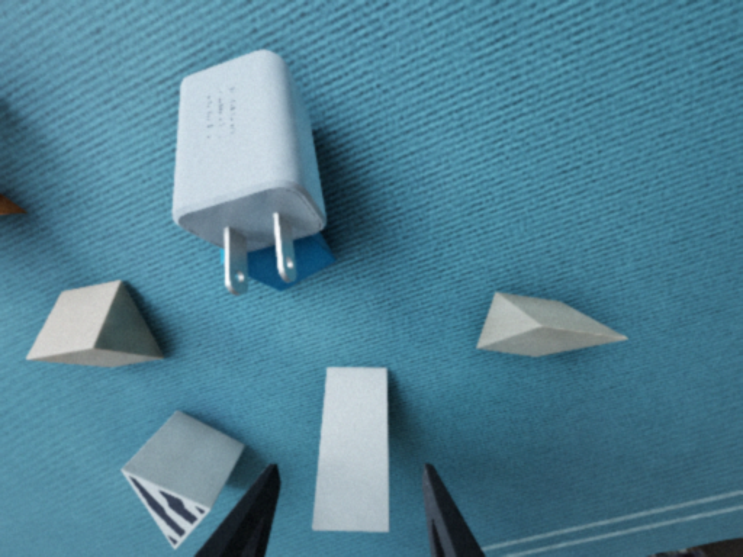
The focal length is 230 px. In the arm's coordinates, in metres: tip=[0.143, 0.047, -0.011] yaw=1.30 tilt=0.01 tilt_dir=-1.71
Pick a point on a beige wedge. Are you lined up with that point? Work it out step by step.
Beige wedge: at (514, 314)
Spot straight below the gripper: (356, 415)
Error right in the picture ≈ 0.060 m
Error up in the picture ≈ 0.068 m
Picture right, in the arm's axes = (cos(yaw), sin(yaw)) = (cos(1.30), sin(1.30)) = (0.267, 0.964)
Picture up, in the arm's axes = (-sin(yaw), cos(yaw)) = (-0.964, 0.267)
Move = error right × picture right + error up × picture up = 0.060 × (0.267, 0.964) + 0.068 × (-0.964, 0.267) = (-0.050, 0.076) m
New position = tip + move = (0.143, 0.047) + (-0.050, 0.076) = (0.093, 0.123) m
Distance to move = √((-0.050)² + 0.076²) = 0.091 m
Lined up (within 0.02 m)? 0.091 ≥ 0.02, so no
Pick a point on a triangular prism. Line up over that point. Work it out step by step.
Triangular prism: at (74, 328)
Spot straight below the gripper: (356, 415)
Error right in the picture ≈ -0.108 m
Error up in the picture ≈ 0.059 m
Picture right, in the arm's axes = (cos(yaw), sin(yaw)) = (cos(1.30), sin(1.30)) = (0.267, 0.964)
Picture up, in the arm's axes = (-sin(yaw), cos(yaw)) = (-0.964, 0.267)
Move = error right × picture right + error up × picture up = -0.108 × (0.267, 0.964) + 0.059 × (-0.964, 0.267) = (-0.086, -0.088) m
New position = tip + move = (0.143, 0.047) + (-0.086, -0.088) = (0.057, -0.041) m
Distance to move = √((-0.086)² + (-0.088)²) = 0.123 m
Lined up to begin with (within 0.02 m)? 0.123 ≥ 0.02, so no
